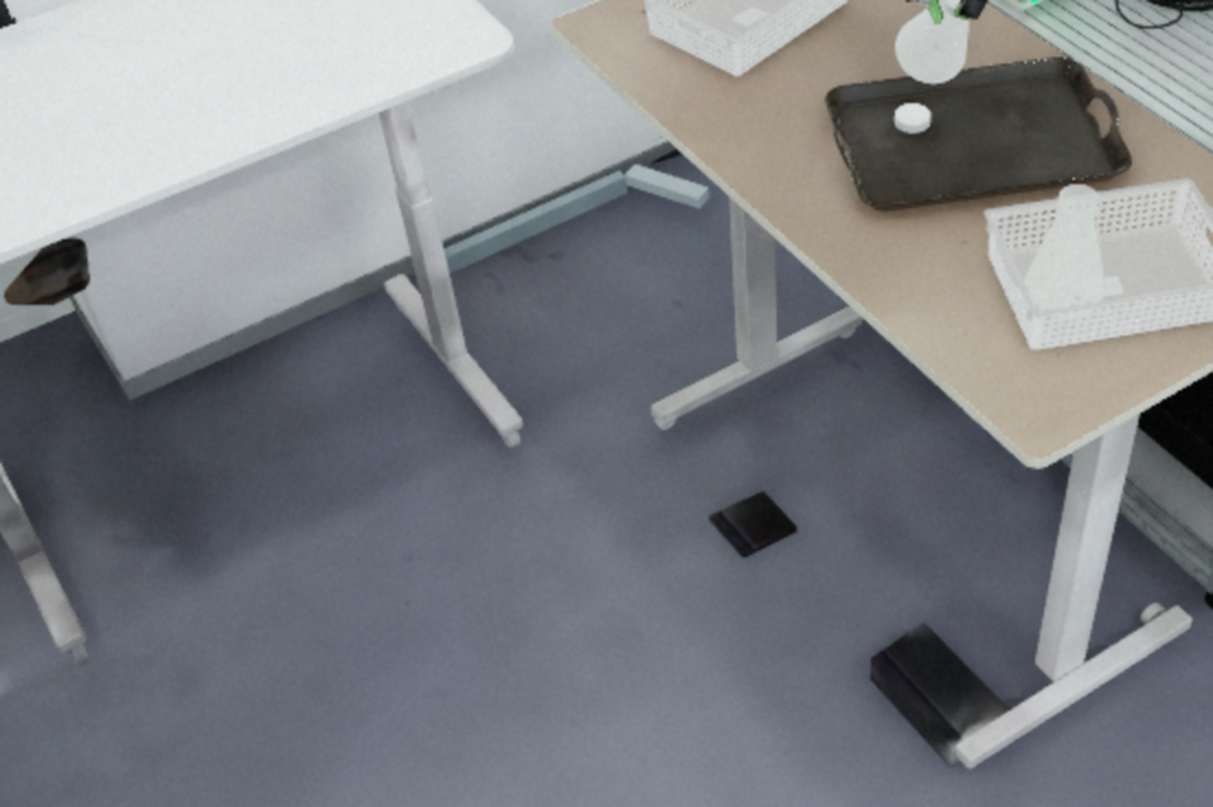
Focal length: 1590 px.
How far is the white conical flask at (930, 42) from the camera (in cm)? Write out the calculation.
Actual size ≈ 10.2 cm
Edges: (904, 24), (962, 64)
Size in pixels = √((962 − 904)² + (64 − 24)²) = 70 px
Distance = focal length × actual size / size in pixels = 1590 × 10.2 / 70 = 231.7 cm
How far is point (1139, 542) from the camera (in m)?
2.975
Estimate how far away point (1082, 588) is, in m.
2.529
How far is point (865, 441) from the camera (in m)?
3.174
